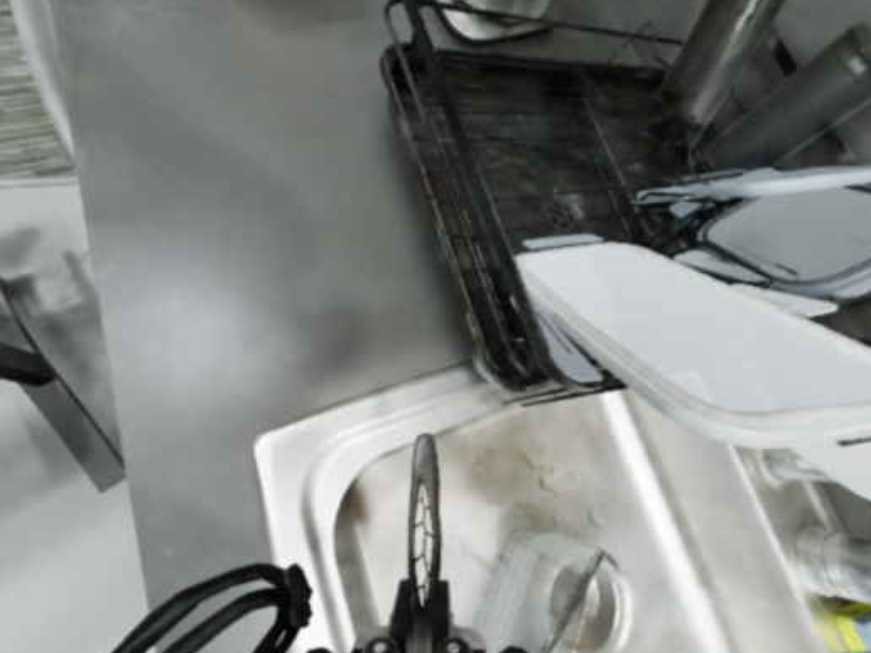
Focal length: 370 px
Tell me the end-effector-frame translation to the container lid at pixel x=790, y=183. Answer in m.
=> Right: 0.205 m; up: 0.207 m; forward: 0.025 m.
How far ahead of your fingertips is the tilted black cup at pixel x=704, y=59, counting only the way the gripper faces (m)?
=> About 0.120 m.
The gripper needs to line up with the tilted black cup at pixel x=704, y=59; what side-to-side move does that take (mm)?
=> Right: 232 mm.
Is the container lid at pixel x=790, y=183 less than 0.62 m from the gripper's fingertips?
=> Yes.
